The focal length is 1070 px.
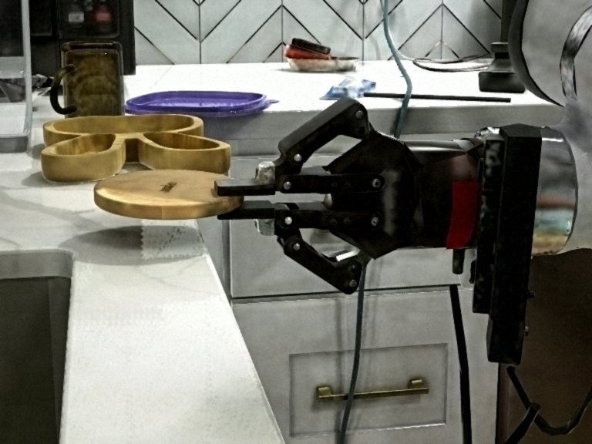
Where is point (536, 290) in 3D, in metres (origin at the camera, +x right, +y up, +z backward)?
(0.334, -0.095, -1.485)

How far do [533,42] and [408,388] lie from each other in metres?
0.80

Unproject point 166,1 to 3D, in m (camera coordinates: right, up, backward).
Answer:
(-0.232, 0.397, -1.925)

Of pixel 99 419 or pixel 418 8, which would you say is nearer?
pixel 99 419

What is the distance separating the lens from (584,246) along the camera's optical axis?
73.0 cm

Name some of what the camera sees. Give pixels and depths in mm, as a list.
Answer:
- shallow round dish (336, 63): 1800 mm
- wooden coaster (136, 202): 660 mm
- brown mug (100, 78): 1211 mm
- purple lid (176, 101): 1394 mm
- thin black rod (501, 99): 1395 mm

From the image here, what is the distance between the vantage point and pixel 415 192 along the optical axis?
690 millimetres

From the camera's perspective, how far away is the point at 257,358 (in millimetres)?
1421

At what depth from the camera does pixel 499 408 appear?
1.56 m

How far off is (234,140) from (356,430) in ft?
1.43

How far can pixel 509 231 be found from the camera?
0.63 m

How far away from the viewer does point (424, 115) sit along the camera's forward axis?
1.37 meters

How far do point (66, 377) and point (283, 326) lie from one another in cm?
95.6

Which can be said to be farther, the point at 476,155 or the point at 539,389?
the point at 539,389

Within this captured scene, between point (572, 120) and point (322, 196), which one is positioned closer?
point (572, 120)

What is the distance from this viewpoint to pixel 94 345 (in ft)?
1.66

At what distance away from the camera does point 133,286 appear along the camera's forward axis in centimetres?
59.9

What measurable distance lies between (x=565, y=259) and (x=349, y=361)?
33.2 centimetres
